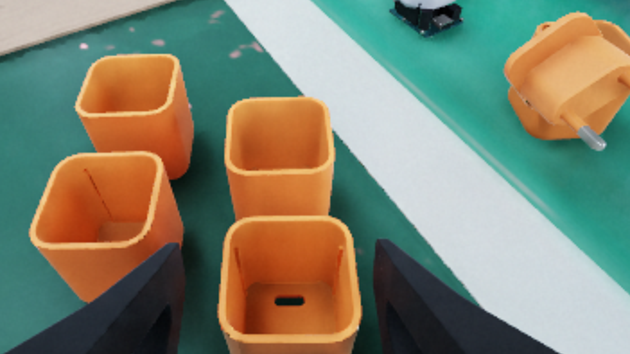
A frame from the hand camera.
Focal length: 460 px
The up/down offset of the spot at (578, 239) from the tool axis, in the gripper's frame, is 0.9 inches down.
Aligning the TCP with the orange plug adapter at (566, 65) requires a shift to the right.
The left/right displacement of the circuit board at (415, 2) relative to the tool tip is 2.7 inches right.
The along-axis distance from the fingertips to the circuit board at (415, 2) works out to 5.9 inches.
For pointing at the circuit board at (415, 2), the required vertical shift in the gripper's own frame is up.
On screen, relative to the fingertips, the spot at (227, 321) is lower.
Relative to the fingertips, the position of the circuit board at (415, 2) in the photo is higher.
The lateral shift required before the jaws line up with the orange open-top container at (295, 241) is 0.2 inches right.
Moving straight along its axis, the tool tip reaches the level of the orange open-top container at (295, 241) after 0.4 inches.
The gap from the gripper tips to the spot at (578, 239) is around 4.4 inches.
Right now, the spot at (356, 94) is 4.2 inches from the gripper tips.
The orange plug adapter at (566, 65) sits 5.8 inches from the camera.
